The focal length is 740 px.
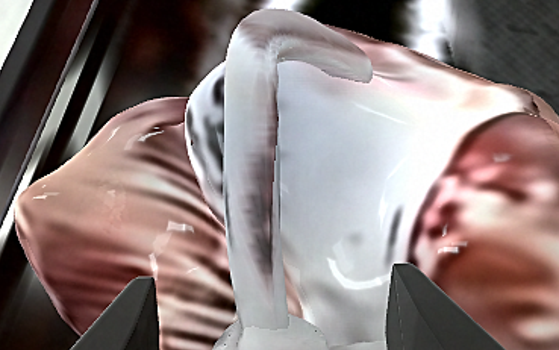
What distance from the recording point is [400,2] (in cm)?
27.6

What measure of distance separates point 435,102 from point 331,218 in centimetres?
5.2

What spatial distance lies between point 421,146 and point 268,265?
5.4 cm

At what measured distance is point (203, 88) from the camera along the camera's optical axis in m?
0.174

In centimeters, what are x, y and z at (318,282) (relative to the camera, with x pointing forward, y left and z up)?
(15.5, -0.8, -2.2)

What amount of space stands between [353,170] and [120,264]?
6.7 centimetres

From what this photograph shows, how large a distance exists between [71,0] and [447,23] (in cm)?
14.7

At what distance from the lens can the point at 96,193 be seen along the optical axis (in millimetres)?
190

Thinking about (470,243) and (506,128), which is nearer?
(470,243)

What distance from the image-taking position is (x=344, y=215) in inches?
6.32

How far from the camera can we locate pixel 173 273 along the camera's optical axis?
7.52 inches

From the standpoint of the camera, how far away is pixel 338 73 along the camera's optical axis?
18.1cm

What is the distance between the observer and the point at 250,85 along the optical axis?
0.140 m

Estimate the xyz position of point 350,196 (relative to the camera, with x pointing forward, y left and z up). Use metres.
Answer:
(0.163, -0.016, -0.005)

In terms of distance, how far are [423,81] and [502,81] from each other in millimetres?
73

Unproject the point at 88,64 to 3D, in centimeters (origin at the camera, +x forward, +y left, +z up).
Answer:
(25.9, 6.6, 3.9)

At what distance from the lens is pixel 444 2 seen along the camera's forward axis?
27.7 centimetres

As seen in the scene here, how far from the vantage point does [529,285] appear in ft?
0.479

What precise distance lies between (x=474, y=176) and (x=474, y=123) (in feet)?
0.070
